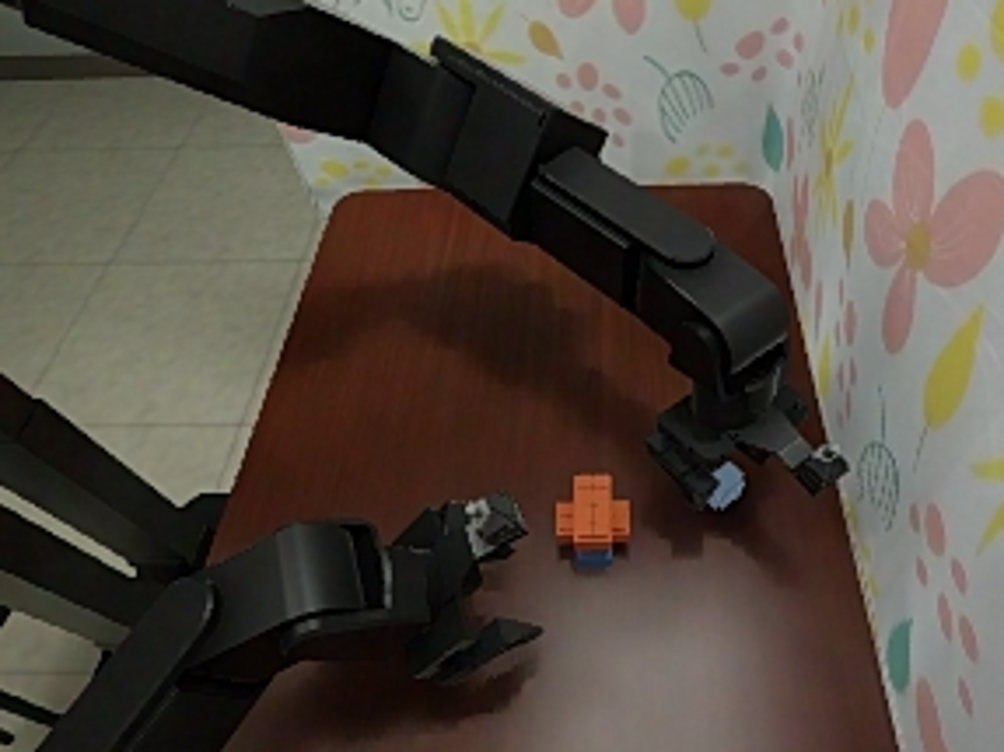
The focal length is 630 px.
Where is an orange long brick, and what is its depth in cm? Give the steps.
Position in the image: (589, 536)
Opposite edges: (592, 476), (592, 548)
Size in the image = 548 − 476 = 72 px
Physical size ≈ 6.3 cm
Depth = focal length × physical size ÷ size in the image = 630 × 6.3 ÷ 72 = 55.1 cm
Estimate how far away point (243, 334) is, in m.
1.75
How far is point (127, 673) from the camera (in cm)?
34.3
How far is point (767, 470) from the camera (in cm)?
62.0
